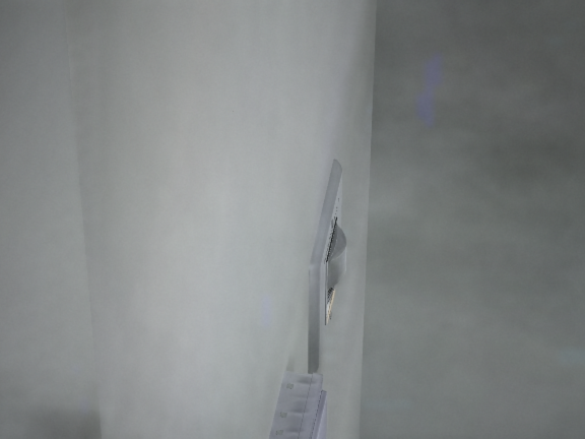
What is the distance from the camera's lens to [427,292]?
6.686 feet

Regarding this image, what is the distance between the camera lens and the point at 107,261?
98.5 centimetres

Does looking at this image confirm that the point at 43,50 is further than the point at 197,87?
No

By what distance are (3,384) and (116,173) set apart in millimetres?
249

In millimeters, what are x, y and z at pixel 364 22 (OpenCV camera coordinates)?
(43, -117, 1737)

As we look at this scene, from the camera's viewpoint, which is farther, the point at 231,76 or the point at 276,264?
the point at 276,264

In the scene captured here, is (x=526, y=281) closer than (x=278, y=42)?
No

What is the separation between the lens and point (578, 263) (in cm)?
197.5

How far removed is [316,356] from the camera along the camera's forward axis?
1.72 metres

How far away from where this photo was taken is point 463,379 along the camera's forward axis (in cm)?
211.9

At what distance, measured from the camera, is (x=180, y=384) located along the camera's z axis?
1.21 meters

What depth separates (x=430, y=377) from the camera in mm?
2125

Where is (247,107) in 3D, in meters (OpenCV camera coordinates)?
(-0.020, -0.049, 1.277)

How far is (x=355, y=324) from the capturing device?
79.59 inches

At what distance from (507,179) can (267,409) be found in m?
0.41

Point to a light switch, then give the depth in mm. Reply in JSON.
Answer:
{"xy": [330, 230], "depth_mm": 1674}

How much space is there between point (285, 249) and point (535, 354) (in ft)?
1.94

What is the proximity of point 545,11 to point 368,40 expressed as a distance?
109 mm
